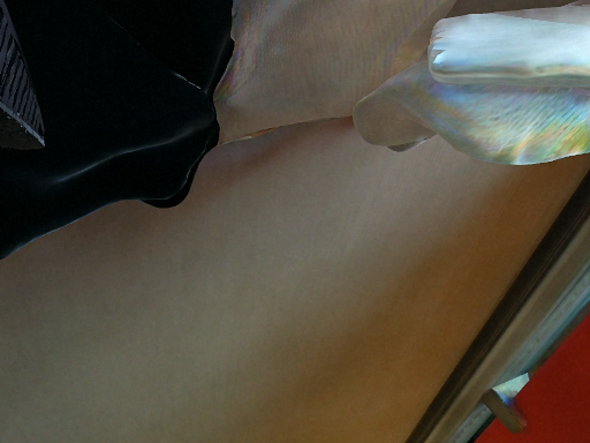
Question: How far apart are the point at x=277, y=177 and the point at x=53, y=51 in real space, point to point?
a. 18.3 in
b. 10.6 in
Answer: b. 10.6 in

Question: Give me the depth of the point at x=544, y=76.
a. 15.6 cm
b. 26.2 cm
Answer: b. 26.2 cm

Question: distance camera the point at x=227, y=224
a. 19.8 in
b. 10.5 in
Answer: a. 19.8 in

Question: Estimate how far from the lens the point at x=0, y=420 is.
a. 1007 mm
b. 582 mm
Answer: b. 582 mm

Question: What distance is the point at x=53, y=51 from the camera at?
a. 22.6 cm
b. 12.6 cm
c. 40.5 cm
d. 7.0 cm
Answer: a. 22.6 cm

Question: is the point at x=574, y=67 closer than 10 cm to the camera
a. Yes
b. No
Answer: b. No

